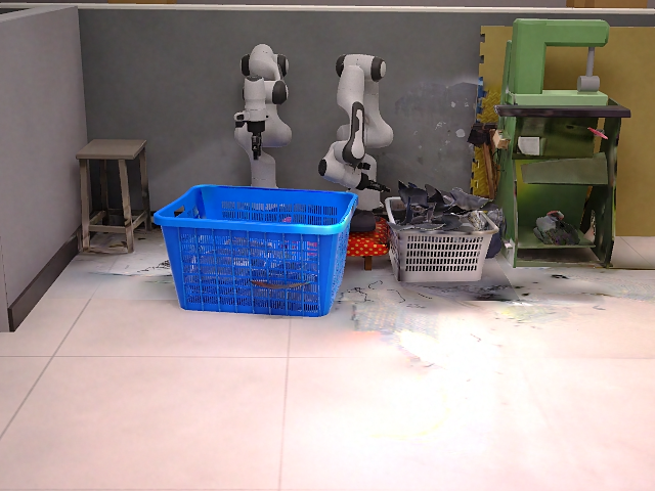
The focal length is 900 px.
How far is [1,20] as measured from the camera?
3144 millimetres

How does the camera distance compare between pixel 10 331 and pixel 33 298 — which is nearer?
pixel 10 331

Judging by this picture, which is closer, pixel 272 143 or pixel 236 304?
pixel 236 304

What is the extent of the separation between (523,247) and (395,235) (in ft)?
2.00

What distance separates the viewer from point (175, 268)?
3.39m

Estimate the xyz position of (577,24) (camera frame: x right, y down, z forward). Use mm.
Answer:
(1080, -957, 3872)

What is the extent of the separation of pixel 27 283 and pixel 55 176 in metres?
0.58

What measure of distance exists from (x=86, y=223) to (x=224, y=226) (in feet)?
3.61

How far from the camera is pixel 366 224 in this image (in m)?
3.85

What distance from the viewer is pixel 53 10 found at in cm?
376.5

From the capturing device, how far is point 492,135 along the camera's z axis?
4252 millimetres

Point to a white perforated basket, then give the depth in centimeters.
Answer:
(400, 239), 370.9 centimeters

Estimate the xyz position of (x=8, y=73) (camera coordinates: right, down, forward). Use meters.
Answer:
(-1.142, -0.618, 3.212)

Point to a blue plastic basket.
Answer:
(205,208)

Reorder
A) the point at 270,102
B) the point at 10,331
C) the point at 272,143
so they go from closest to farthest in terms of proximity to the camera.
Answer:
1. the point at 10,331
2. the point at 270,102
3. the point at 272,143

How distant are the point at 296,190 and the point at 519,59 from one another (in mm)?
1144

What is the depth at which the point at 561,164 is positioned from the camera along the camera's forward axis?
3989mm

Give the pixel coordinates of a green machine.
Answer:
(531,123)

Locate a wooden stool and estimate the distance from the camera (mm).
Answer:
(122,151), 4003 mm

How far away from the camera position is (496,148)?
4188 millimetres

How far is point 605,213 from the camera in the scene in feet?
13.24
